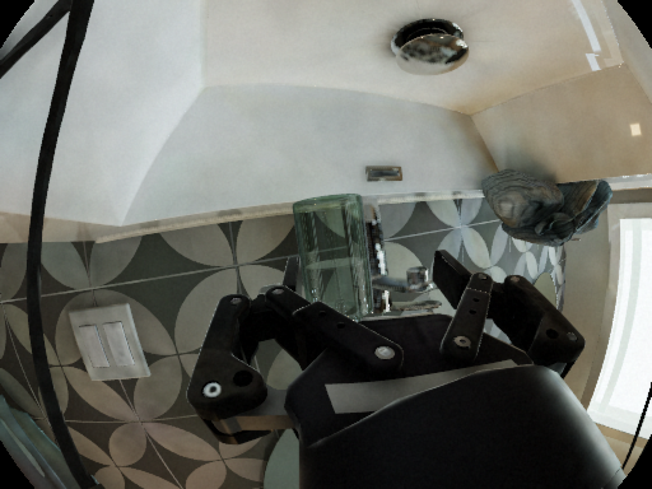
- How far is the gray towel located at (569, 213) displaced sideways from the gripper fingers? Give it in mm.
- Right: 361mm
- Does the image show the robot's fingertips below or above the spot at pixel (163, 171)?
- Below
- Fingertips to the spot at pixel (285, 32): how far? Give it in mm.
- ~183mm
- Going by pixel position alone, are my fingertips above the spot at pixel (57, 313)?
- Yes
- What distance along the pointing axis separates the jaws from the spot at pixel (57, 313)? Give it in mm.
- ~36mm
